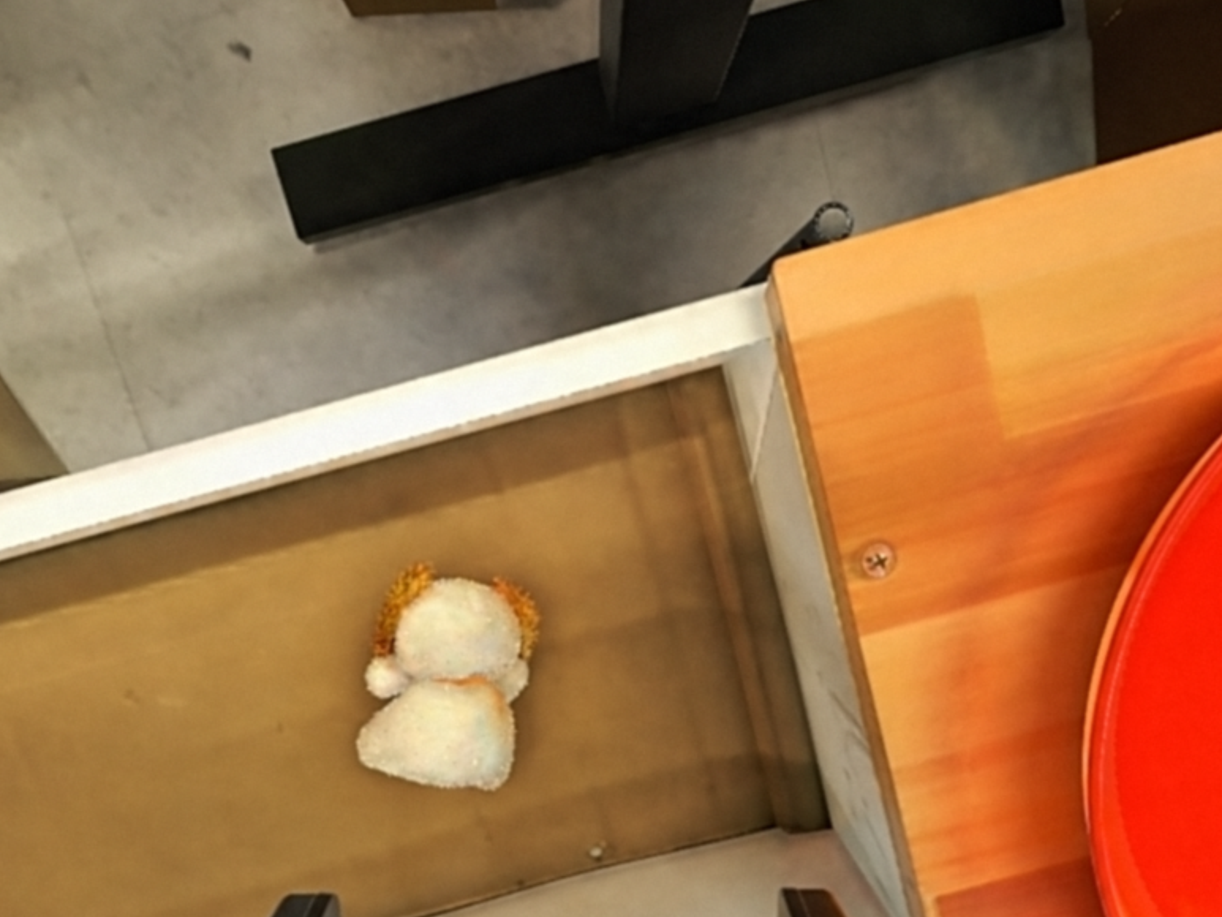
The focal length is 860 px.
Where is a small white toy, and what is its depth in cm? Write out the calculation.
Position in the image: (448, 669)
Edges: (430, 783), (464, 578)
Size in pixels = √((464 − 430)² + (783 − 578)²) = 208 px
Real size ≈ 5.7 cm
Distance = focal length × real size ÷ size in pixels = 860 × 5.7 ÷ 208 = 23.6 cm
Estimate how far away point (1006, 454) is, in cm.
17.0
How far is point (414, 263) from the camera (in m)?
0.706
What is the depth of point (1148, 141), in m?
0.625
